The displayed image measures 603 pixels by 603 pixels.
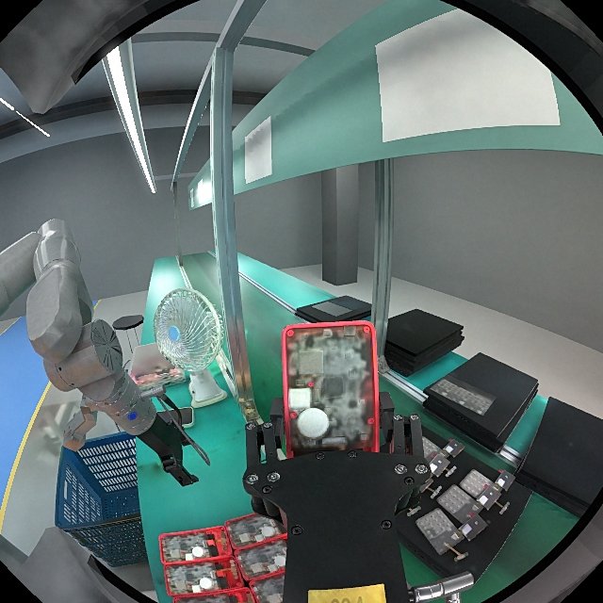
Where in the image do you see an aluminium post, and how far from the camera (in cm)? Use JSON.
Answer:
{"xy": [223, 195], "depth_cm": 52.1}

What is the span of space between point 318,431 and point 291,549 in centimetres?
9.5

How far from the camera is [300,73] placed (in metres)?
0.561

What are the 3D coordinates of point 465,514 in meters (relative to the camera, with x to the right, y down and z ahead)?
(0.297, 0.386, 0.324)

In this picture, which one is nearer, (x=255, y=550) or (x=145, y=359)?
(x=255, y=550)

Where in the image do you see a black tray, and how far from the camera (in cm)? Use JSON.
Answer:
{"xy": [483, 377], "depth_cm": 68.7}

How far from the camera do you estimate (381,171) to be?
0.683 metres

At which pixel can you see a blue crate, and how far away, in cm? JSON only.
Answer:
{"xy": [88, 480], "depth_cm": 85.0}

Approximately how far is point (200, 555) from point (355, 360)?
0.434 m

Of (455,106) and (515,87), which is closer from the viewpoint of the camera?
(515,87)

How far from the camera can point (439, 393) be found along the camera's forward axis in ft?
2.121

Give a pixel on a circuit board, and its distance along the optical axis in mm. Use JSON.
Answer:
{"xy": [471, 487], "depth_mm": 377}

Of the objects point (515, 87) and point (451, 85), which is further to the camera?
point (451, 85)

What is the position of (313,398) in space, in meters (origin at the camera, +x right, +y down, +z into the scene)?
(0.008, 0.064, 0.173)

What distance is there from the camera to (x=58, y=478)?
61.3 cm

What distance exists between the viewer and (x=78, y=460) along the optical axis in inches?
32.54

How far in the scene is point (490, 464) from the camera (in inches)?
17.62

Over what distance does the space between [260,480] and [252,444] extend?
29 millimetres

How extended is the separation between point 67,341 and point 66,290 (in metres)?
0.060

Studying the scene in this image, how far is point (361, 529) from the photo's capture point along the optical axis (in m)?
0.079

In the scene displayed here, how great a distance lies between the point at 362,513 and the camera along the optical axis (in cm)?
8.7
